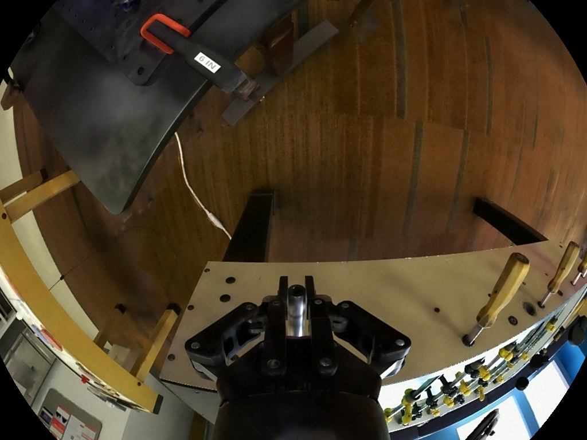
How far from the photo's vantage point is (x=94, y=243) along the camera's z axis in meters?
1.131

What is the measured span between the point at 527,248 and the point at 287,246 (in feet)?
3.590

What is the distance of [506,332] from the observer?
24.5 cm

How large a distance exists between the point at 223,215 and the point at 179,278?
0.579 m

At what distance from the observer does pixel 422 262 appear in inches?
18.46

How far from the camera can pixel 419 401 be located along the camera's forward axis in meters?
0.638

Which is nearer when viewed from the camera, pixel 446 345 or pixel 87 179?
pixel 87 179

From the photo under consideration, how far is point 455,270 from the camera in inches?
16.93

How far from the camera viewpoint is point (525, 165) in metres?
0.908

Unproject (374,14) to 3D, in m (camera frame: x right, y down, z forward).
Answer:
(0.353, -0.896, 0.625)

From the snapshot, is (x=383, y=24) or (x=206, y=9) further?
(x=383, y=24)

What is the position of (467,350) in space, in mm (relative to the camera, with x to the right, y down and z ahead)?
(288, 216, 243)

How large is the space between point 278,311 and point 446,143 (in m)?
1.170

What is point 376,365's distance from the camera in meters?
0.099

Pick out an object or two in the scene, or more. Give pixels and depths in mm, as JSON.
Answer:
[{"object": "foosball rod", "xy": [452, 392], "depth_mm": 374}]

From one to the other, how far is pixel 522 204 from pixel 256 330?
78.28 inches

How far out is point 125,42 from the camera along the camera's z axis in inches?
4.26

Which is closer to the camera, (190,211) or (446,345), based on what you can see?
(446,345)
